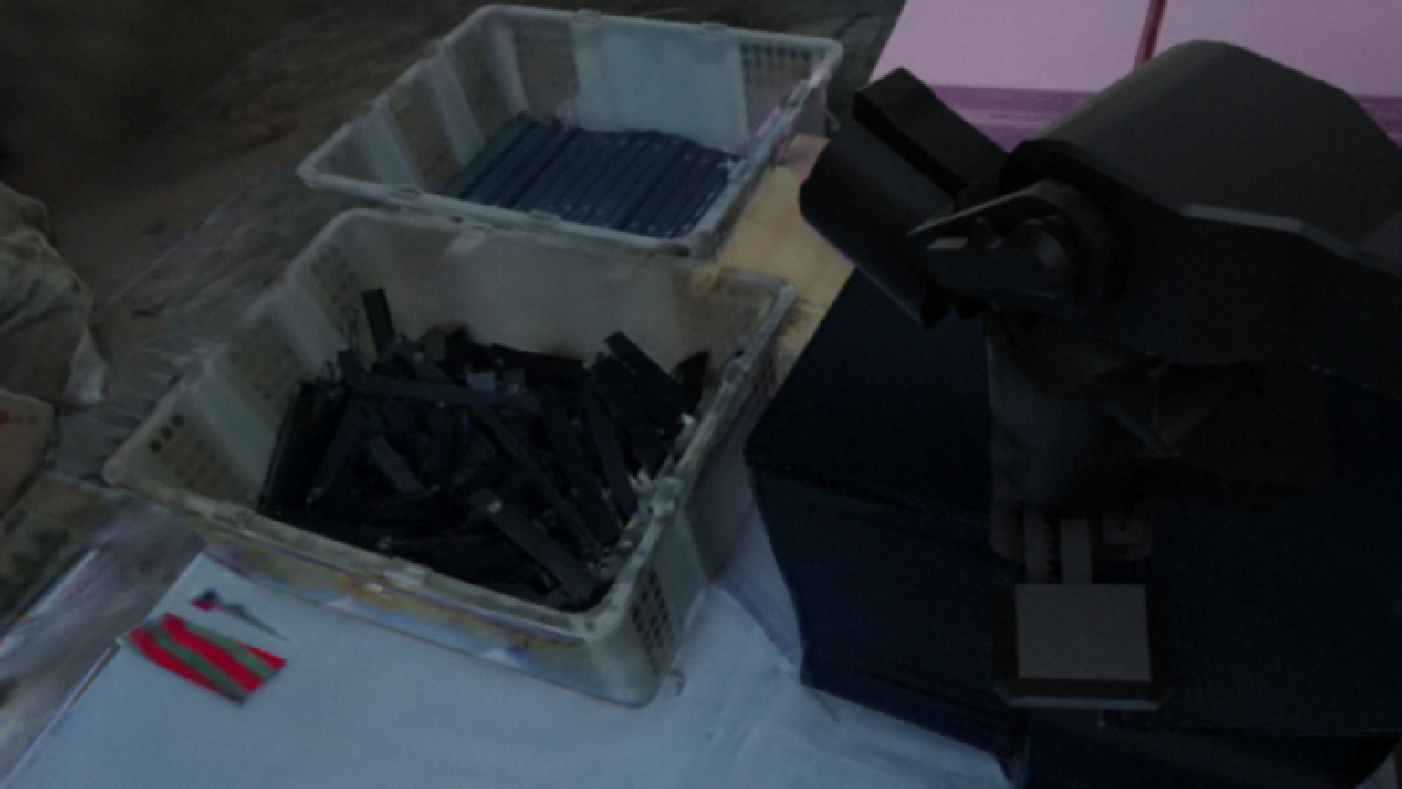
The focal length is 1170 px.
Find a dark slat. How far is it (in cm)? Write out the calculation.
Pixel: (453, 393)
Opposite edges: (357, 383), (541, 406)
Size in the image = √((541 − 357)² + (406 − 383)²) = 185 px
True size ≈ 16.8 cm
Distance from the camera = focal length × true size ÷ size in the image = 1170 × 16.8 ÷ 185 = 106.2 cm
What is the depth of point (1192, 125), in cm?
27.7
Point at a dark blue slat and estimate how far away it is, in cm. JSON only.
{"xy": [652, 147], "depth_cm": 136.0}
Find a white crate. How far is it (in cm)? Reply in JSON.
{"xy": [446, 108], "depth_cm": 135.6}
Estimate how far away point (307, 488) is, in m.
1.033
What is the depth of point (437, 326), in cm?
117.9
